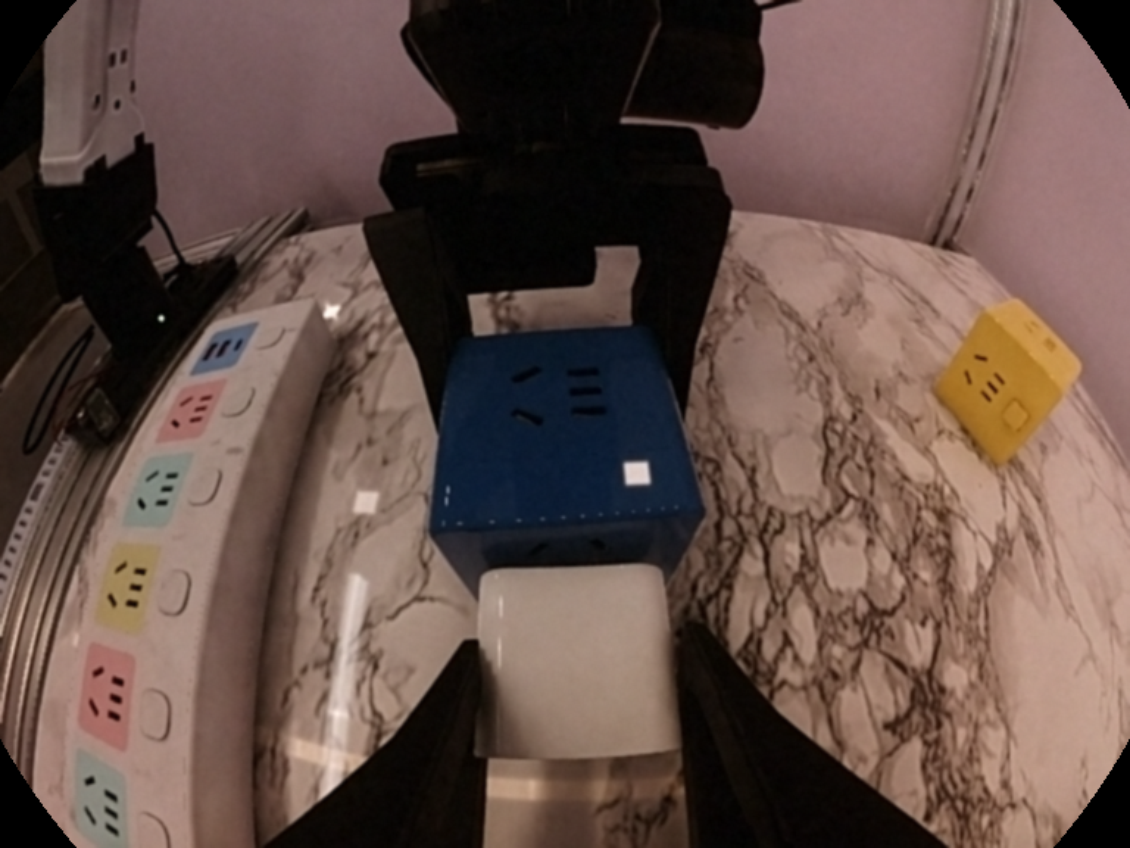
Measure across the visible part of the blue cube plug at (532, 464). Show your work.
Real span ≈ 5.6 cm
Edge pixels: (434, 472), (691, 452)
Span in the image = sqrt((691 - 434)^2 + (472 - 452)^2) = 258 px
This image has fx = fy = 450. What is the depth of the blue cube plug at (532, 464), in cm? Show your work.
Distance from the camera = focal length * real span / span in the image = 450 * 5.6 / 258 = 9.8 cm
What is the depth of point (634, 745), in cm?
6.9
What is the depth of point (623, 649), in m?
0.08
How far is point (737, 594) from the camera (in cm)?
13.1
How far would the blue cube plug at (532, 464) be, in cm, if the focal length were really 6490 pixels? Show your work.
Distance from the camera = focal length * real span / span in the image = 6490 * 5.6 / 258 = 140.9 cm
